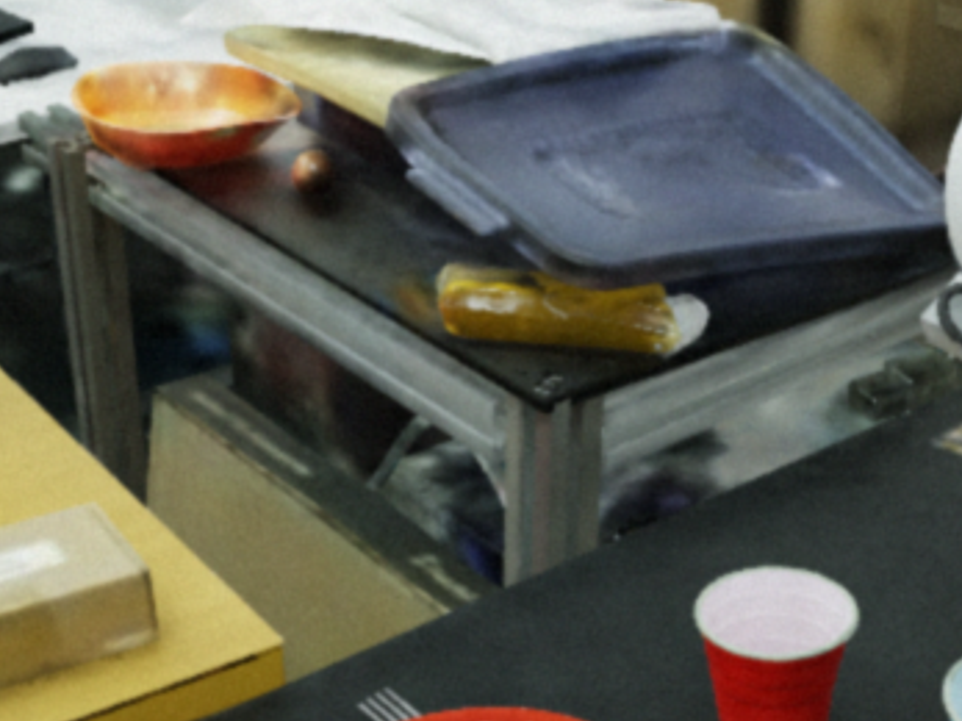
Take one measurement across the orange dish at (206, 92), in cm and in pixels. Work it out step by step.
Physical size ≈ 16.8 cm
Edge pixels: (80, 116), (295, 116)
Size in pixels = 295 - 80 = 215 px
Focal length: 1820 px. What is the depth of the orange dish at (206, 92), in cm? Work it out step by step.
Distance = focal length · physical size / size in pixels = 1820 · 16.8 / 215 = 142.2 cm
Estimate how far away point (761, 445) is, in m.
1.468
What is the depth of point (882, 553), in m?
1.108
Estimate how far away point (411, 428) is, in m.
1.316
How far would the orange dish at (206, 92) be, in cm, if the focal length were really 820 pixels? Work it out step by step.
Distance = focal length · physical size / size in pixels = 820 · 16.8 / 215 = 64.1 cm
